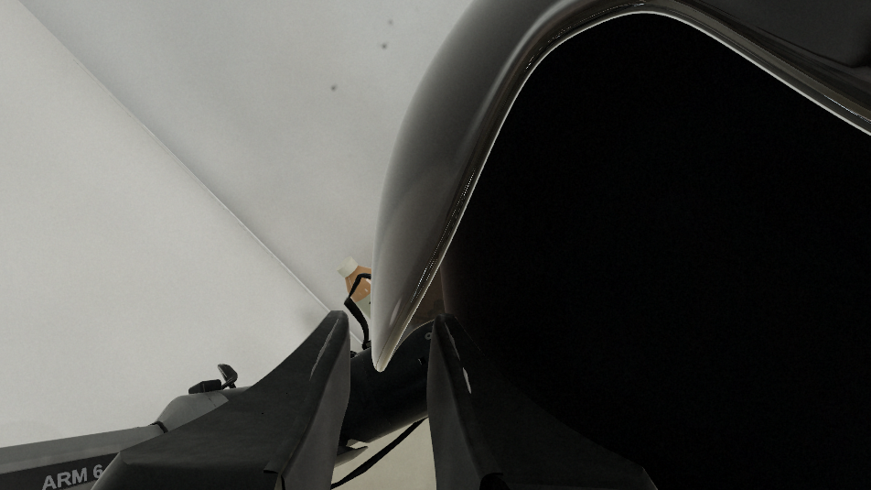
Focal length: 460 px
### Side of point (486, 276) with respect to the end effector: left or right?
right

### Am I to the right of point (2, 467), meaning I should slide left? Reply YES or NO.
YES

### What is the remaining forward travel for the fingers to reach point (2, 467)? No need to be exact.
2 centimetres

